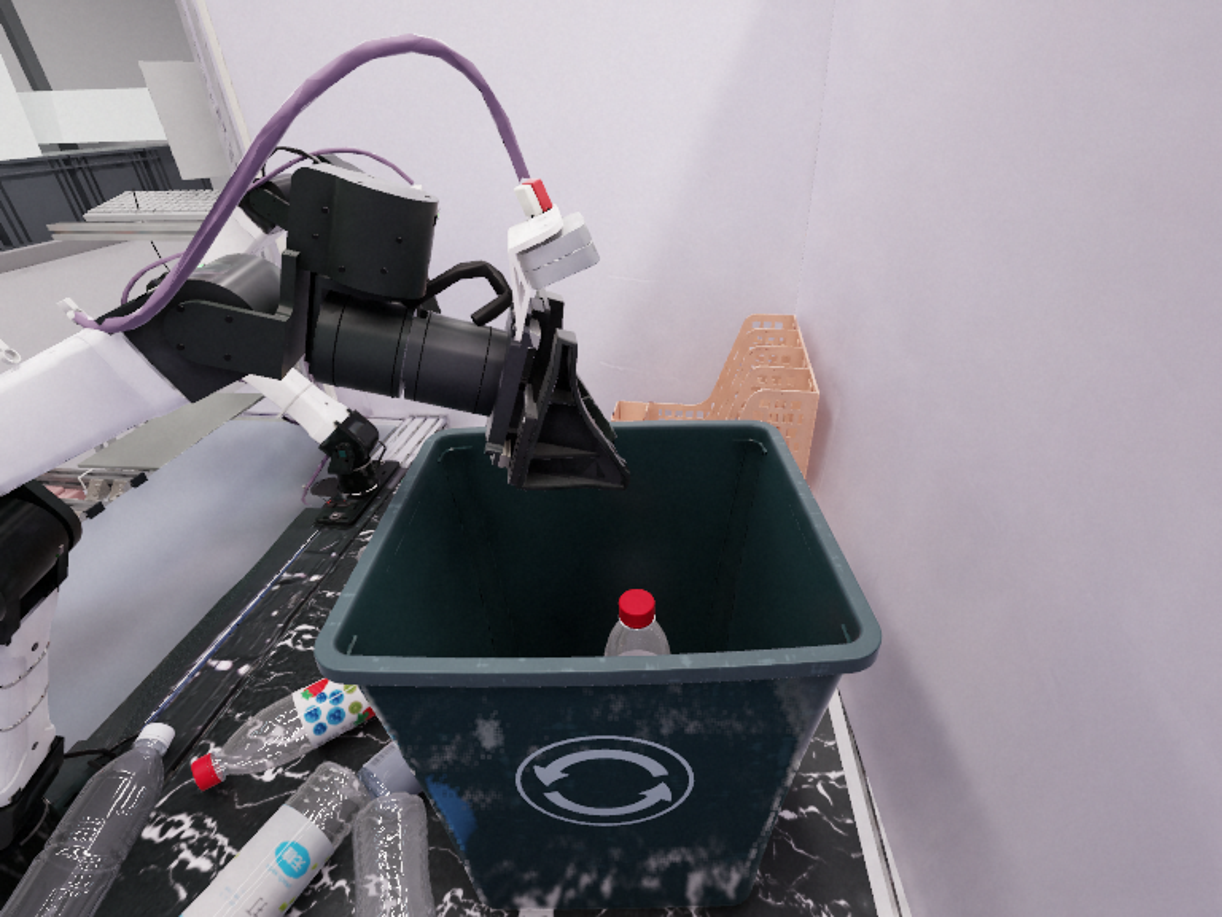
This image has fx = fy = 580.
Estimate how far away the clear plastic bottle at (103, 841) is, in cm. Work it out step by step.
Actual span ≈ 6.7 cm
Edges: (63, 816), (127, 856)
Span in pixels = √((127 − 63)² + (856 − 816)²) = 75 px
Depth = focal length × actual span ÷ span in pixels = 580 × 6.7 ÷ 75 = 51.8 cm
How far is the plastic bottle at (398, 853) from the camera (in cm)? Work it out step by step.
Actual span ≈ 6.2 cm
Edges: (353, 855), (427, 853)
Span in pixels = √((427 − 353)² + (855 − 853)²) = 74 px
Depth = focal length × actual span ÷ span in pixels = 580 × 6.2 ÷ 74 = 48.6 cm
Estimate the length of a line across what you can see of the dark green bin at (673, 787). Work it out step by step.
Actual span ≈ 29.0 cm
Edges: (317, 664), (871, 664)
Span in pixels = 871 − 317 = 554 px
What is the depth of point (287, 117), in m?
0.22
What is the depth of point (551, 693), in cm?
32.1
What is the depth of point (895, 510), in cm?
58.9
